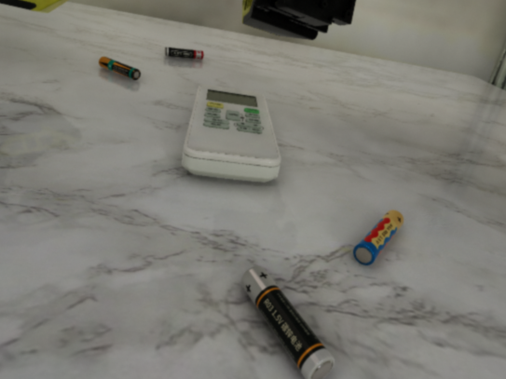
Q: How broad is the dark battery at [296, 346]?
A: 1.0 cm
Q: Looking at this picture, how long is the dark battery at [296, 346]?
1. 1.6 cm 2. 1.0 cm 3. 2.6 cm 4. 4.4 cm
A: 4
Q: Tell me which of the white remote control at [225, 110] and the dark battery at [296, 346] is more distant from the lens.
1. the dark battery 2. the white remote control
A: 2
